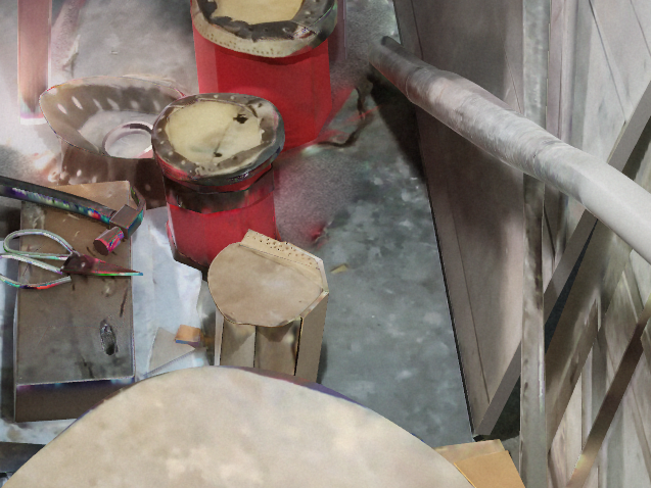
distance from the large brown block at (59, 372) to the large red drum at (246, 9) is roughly 2 ft
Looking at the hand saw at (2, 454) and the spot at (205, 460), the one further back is the hand saw at (2, 454).
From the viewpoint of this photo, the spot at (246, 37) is 9 ft away.
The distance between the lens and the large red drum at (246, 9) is 9 ft.
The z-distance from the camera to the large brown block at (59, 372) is 8 ft.
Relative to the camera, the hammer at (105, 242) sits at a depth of 9 ft.
